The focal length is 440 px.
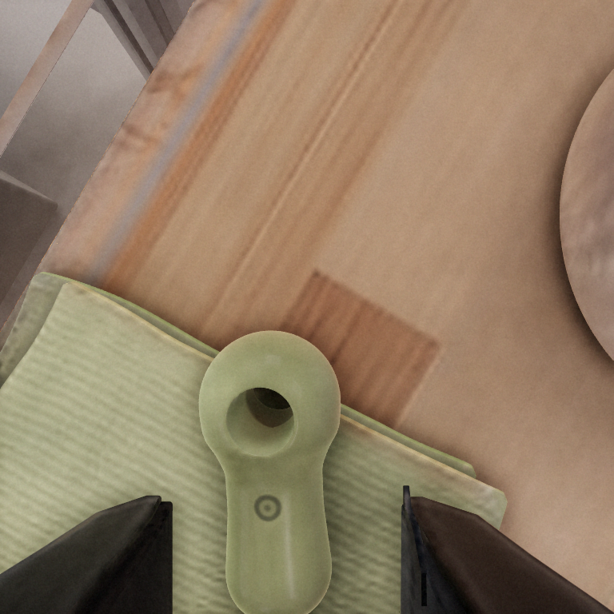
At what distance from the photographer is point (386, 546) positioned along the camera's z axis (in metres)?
0.085

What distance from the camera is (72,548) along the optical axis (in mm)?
56

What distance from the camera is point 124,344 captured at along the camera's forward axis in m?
0.084

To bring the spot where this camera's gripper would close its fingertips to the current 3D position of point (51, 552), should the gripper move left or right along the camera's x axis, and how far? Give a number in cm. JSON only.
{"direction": "left", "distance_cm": 2.9}

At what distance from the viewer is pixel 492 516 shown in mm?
85

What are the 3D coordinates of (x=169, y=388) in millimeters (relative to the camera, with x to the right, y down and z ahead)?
(-27, 16, 84)

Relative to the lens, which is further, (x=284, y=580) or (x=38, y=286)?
(x=38, y=286)

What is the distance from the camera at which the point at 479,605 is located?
1.73 inches

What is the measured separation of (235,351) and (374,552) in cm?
5.1

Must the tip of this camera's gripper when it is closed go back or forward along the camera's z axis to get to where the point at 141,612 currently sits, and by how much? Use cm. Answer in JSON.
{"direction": "back", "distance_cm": 1.7}

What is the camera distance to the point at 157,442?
0.084m

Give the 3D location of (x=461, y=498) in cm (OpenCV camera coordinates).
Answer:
(3.0, 3.7, 8.5)

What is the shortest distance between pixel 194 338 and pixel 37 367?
0.029m

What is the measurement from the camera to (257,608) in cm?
6.6

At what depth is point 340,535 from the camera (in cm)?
8.5

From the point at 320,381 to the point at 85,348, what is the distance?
0.048 metres

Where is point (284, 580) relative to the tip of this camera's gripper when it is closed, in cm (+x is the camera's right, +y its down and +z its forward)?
(0.0, -0.1, -0.6)

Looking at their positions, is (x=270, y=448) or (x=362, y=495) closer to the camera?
(x=270, y=448)

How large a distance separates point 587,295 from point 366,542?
6.4 cm

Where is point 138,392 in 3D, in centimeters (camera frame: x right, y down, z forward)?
(-3.2, 1.6, 8.4)

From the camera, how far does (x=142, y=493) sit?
0.084 metres

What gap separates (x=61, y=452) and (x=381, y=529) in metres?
0.064

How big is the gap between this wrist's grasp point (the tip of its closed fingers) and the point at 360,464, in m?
0.022
